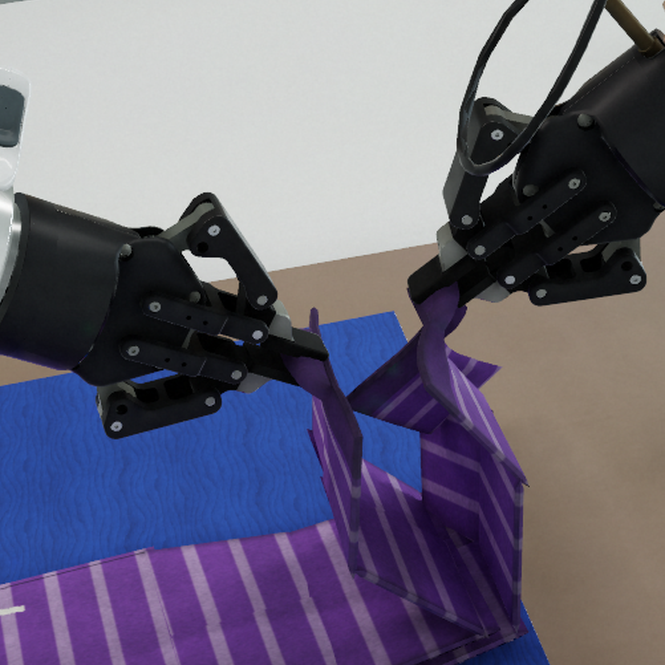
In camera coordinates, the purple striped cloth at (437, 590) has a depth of 0.911 meters.
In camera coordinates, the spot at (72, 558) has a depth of 1.034 meters.
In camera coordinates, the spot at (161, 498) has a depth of 1.074 meters.
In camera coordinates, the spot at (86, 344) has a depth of 0.812 meters.
